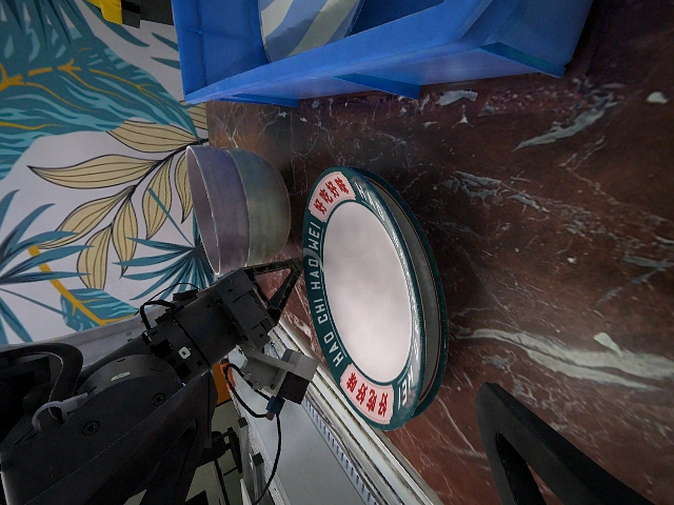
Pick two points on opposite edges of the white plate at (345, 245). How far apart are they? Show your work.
Actual size ≈ 18.3 cm
Edge pixels: (338, 166), (390, 430)
Size in the image = sqrt((390 - 338)^2 + (430 - 166)^2) = 269 px
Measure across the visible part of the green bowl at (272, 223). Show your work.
Actual size ≈ 12.7 cm
Edge pixels: (250, 150), (272, 257)
Size in the image = sqrt((272 - 250)^2 + (257 - 150)^2) = 109 px
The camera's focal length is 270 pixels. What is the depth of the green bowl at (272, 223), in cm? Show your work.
Distance = focal length * actual size / size in the image = 270 * 12.7 / 109 = 31.5 cm
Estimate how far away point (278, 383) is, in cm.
25.9
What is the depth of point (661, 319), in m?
0.108
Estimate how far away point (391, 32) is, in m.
0.072
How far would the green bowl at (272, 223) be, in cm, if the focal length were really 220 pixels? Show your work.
Distance = focal length * actual size / size in the image = 220 * 12.7 / 109 = 25.6 cm
